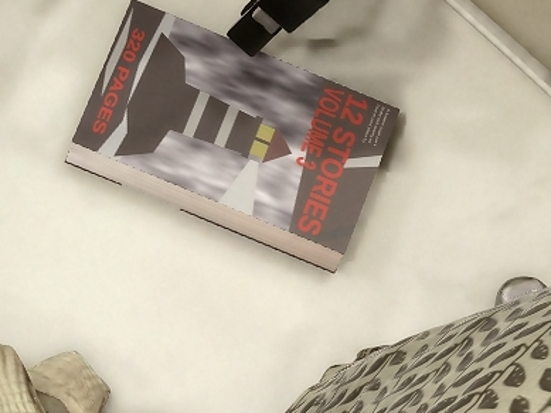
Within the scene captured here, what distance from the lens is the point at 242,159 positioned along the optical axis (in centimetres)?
235.3

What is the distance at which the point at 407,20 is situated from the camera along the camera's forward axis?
2442mm

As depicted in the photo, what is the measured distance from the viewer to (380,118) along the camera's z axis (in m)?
2.377

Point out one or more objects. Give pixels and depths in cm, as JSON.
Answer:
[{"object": "book", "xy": [199, 140], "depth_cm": 235.3}]

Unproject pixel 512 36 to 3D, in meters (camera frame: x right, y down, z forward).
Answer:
(0.144, -0.104, 2.452)

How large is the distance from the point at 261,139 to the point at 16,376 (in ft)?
0.712

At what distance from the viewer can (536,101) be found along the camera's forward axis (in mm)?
2430

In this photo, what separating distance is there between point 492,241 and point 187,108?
197mm

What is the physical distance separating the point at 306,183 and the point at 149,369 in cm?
14.4

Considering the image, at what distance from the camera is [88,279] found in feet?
7.671

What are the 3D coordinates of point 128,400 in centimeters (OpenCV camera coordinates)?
(-8.5, 11.2, 231.3)

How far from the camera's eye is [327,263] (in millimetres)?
2357

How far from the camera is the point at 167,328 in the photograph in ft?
7.659

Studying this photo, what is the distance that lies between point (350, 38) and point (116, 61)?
0.152 m

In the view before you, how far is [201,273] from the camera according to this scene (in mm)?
2351
